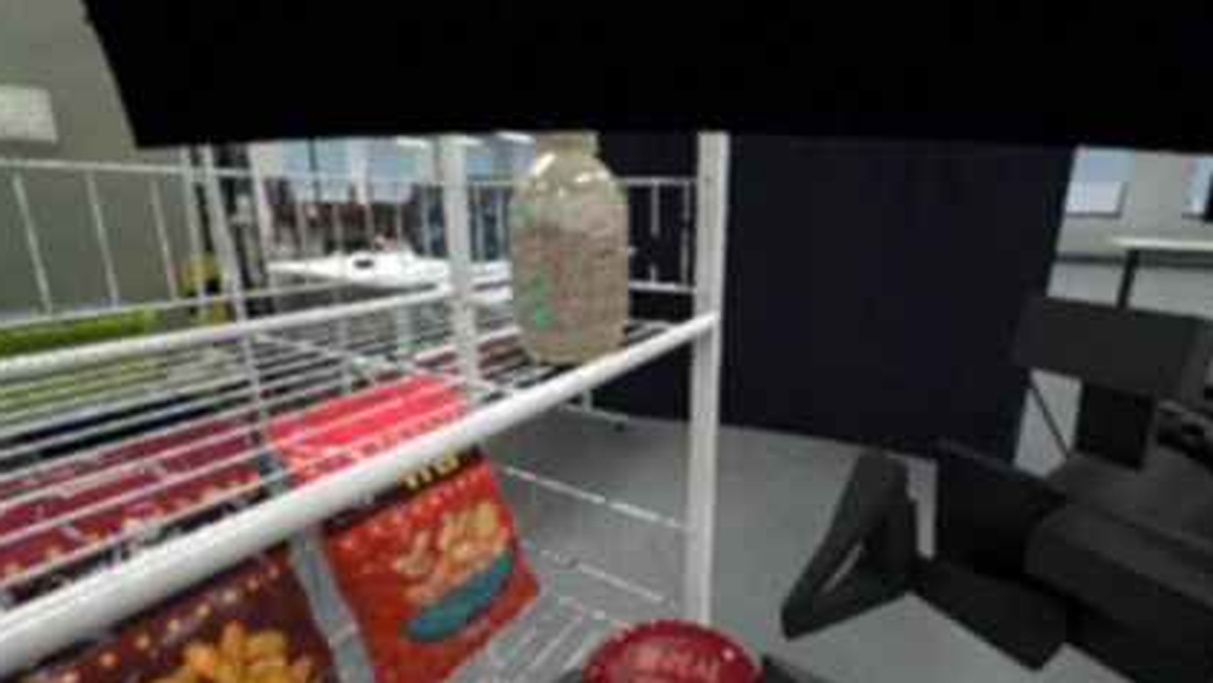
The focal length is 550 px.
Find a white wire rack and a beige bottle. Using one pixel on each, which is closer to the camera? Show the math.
White wire rack: pixel (116, 595), depth ≈ 10.8 cm
Beige bottle: pixel (589, 289), depth ≈ 26.9 cm
Comparison: 10.8 < 26.9
Closer: white wire rack
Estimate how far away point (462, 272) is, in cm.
49.9
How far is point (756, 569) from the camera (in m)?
1.464
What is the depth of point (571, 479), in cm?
192.3
